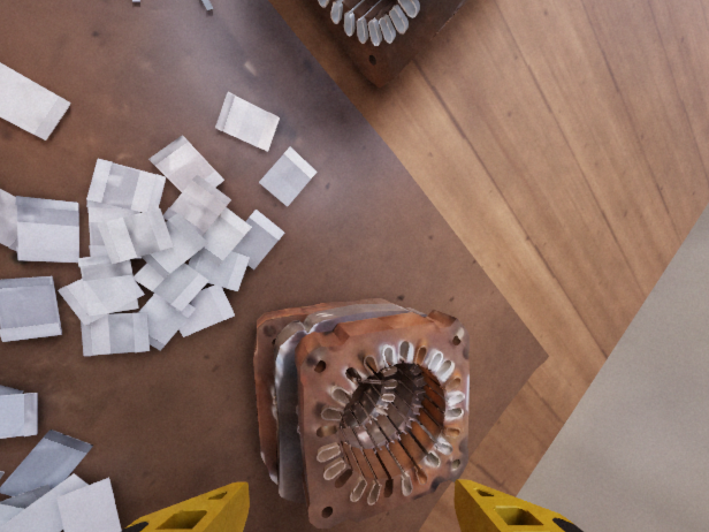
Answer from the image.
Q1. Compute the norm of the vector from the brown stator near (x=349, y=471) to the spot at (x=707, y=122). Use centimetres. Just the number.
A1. 67.1

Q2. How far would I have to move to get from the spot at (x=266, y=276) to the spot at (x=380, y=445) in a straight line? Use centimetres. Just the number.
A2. 14.7

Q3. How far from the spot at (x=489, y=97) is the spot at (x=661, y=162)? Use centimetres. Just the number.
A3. 31.0

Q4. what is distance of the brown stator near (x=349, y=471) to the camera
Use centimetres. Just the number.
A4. 16.0

